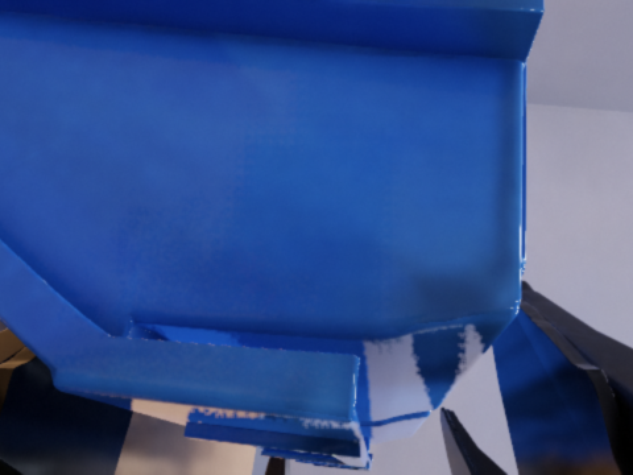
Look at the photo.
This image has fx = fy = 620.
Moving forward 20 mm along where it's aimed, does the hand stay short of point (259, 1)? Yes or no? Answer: no
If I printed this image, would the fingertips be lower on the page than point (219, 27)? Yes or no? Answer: yes
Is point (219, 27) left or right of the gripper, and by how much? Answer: left 1.5 cm
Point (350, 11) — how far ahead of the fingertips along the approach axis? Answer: 0.5 cm
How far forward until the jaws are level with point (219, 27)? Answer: 1.0 cm
